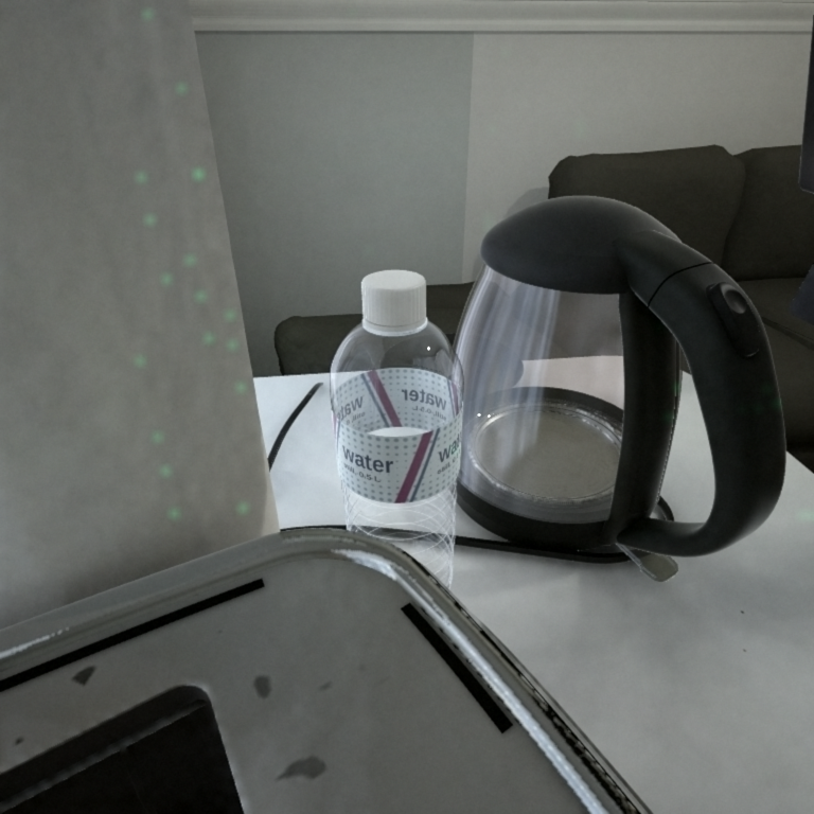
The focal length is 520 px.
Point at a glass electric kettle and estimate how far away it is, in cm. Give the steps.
Pixel: (564, 342)
Opposite edges: (453, 341), (785, 431)
Apparent size = √((785 − 453)² + (431 − 341)²) = 344 px
True size ≈ 17.5 cm
Depth = focal length × true size ÷ apparent size = 520 × 17.5 ÷ 344 = 26.5 cm
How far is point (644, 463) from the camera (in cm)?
29.5
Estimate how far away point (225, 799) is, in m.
0.111
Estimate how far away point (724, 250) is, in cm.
170.4
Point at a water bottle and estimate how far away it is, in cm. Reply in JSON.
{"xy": [387, 435], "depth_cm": 22.4}
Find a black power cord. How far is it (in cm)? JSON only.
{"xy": [602, 556], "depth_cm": 33.4}
